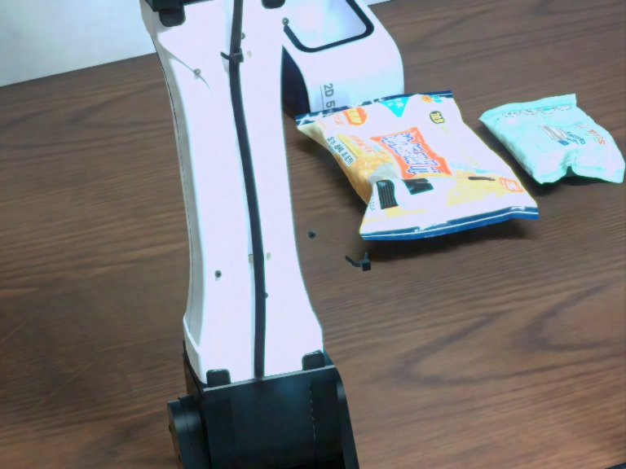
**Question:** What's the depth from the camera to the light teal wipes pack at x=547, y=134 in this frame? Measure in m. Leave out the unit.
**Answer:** 1.43

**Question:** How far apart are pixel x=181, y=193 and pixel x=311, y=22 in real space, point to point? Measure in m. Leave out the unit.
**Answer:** 0.22

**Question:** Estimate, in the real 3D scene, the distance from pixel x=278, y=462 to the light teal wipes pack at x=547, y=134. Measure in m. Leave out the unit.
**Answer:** 0.57

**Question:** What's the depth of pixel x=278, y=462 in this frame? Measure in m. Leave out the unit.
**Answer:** 0.94

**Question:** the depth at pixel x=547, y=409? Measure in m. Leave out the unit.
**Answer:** 1.17

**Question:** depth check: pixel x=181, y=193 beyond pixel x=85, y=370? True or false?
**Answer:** True

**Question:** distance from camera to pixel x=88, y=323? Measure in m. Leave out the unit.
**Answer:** 1.29

